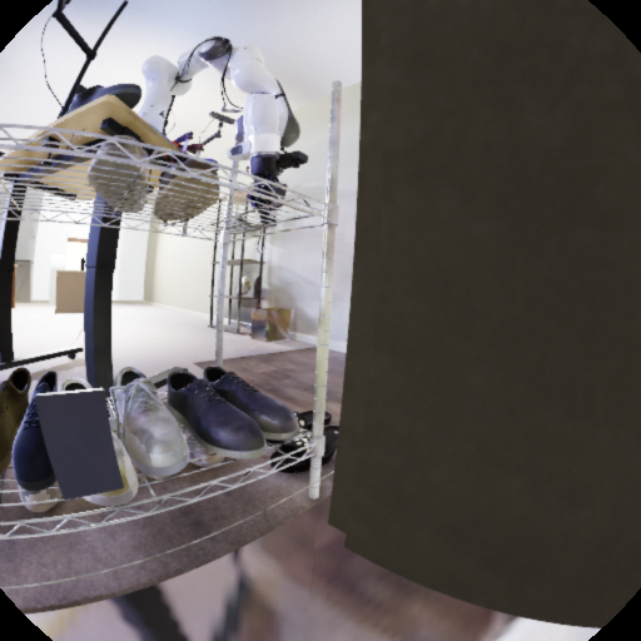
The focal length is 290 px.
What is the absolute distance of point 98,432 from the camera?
211 millimetres

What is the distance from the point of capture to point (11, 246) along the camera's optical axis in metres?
0.705

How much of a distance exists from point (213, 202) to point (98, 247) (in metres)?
0.436

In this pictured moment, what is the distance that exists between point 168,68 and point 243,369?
1498 mm

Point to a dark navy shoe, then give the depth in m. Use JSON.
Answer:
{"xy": [204, 415], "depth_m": 0.455}

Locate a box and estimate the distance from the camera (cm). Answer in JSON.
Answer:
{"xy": [279, 321], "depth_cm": 248.7}

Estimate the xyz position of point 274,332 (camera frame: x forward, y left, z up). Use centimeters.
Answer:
(245.2, 39.3, -10.2)

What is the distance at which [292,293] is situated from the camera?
8.572 feet

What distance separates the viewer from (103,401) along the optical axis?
21.7cm

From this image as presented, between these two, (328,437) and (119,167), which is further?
(328,437)

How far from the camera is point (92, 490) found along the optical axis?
19.9cm

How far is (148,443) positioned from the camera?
332 mm

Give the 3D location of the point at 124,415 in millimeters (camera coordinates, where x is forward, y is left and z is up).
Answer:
(379, 322, -155)

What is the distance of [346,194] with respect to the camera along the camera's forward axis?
7.181 feet

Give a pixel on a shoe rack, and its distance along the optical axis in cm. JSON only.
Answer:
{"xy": [324, 304], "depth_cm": 49.7}

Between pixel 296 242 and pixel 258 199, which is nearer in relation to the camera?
pixel 258 199

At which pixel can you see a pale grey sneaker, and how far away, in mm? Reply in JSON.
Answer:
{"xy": [154, 447], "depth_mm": 331}

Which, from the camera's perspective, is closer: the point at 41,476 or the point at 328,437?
the point at 41,476

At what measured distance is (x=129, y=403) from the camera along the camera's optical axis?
397 millimetres

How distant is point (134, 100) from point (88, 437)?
83.6 centimetres

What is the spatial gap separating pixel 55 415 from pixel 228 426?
0.285 metres
